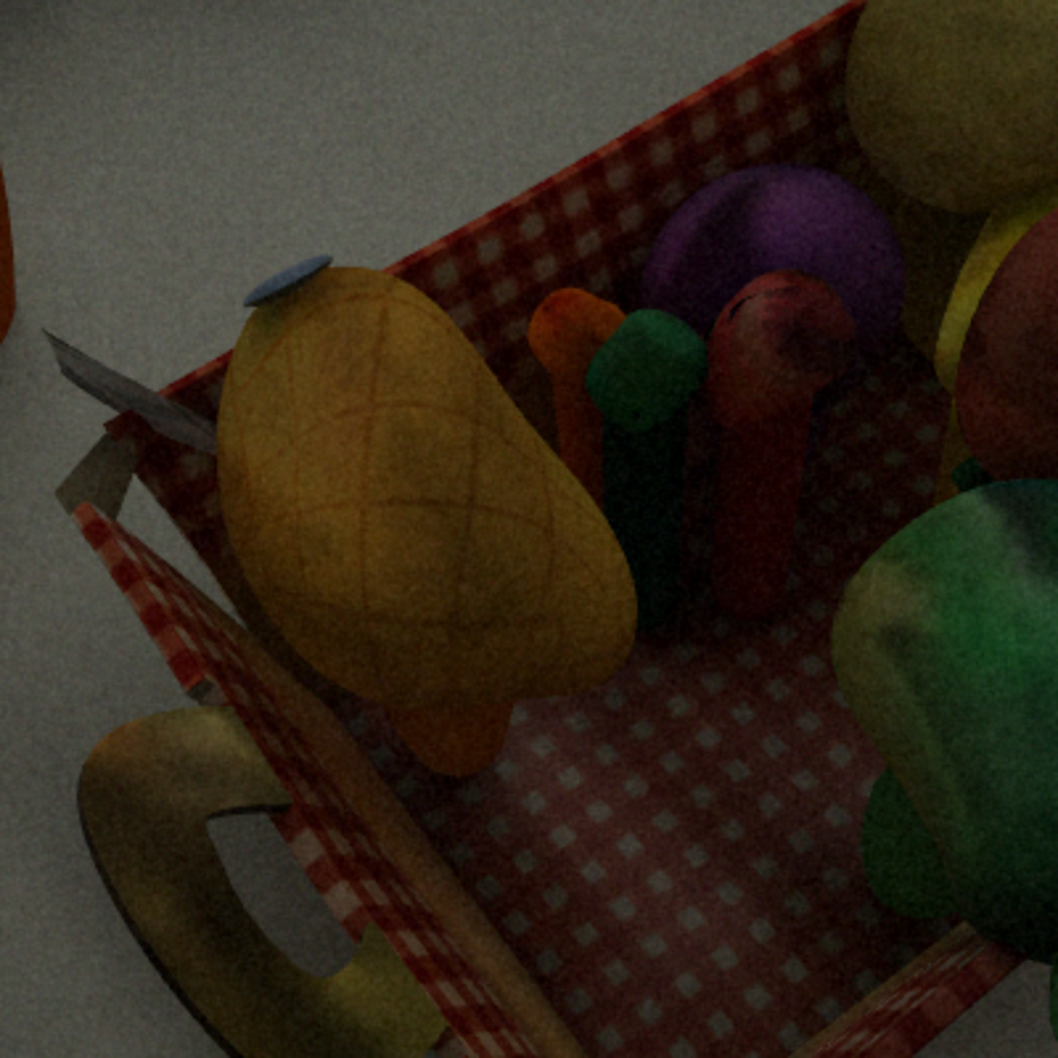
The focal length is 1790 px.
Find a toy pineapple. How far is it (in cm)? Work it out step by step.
Location: (448, 511)
Endpoints: (243, 572), (487, 367)
Size in the image = sqrt((487 - 243)^2 + (572 - 367)^2) = 319 px
Physical size ≈ 5.7 cm
Distance = focal length * physical size / size in the image = 1790 * 5.7 / 319 = 32.0 cm
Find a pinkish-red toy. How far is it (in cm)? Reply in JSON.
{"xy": [749, 387], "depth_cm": 34.0}
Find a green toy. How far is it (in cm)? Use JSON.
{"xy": [659, 353], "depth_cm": 34.8}
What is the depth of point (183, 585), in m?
0.376
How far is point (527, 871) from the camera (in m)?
0.406
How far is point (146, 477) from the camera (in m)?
0.372
